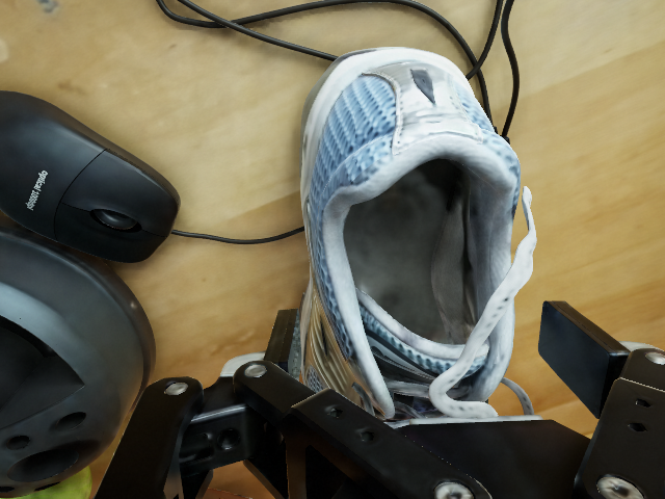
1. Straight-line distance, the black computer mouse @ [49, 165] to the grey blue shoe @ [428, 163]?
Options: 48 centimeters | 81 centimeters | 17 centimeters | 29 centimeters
17 centimeters
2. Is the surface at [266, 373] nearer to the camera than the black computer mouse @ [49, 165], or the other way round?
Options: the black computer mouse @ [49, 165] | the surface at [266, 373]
the surface at [266, 373]
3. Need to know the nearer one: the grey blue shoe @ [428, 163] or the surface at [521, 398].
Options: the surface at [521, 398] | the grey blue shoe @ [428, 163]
the surface at [521, 398]
